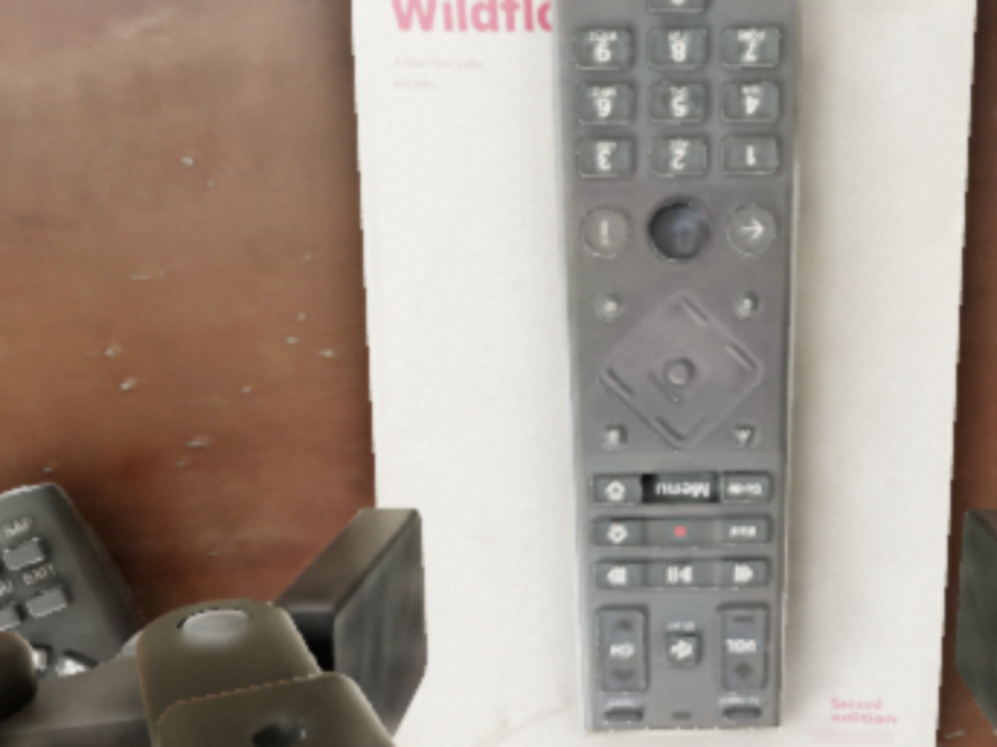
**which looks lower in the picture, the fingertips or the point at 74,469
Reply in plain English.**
The fingertips are lower in the picture.

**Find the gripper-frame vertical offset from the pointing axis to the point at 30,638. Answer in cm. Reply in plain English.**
The up/down move of the end effector in its own frame that lines it up with the point at 30,638 is 4.1 centimeters down.

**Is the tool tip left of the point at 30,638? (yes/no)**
No.

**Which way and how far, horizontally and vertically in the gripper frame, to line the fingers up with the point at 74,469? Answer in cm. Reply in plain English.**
The in-plane displacement from the gripper axis to the point at 74,469 amounts to 13.4 centimeters left and 1.1 centimeters down.

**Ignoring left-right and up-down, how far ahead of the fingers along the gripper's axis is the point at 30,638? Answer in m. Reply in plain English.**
Depth-wise, along the approach, the point at 30,638 lies in front of the fingers by 0.076 meters.

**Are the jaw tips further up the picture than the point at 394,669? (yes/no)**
Yes.

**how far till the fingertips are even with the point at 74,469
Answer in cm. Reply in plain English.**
Counting only the direction the gripper points, the point at 74,469 is ahead of the jaw tips by 10.0 centimeters.

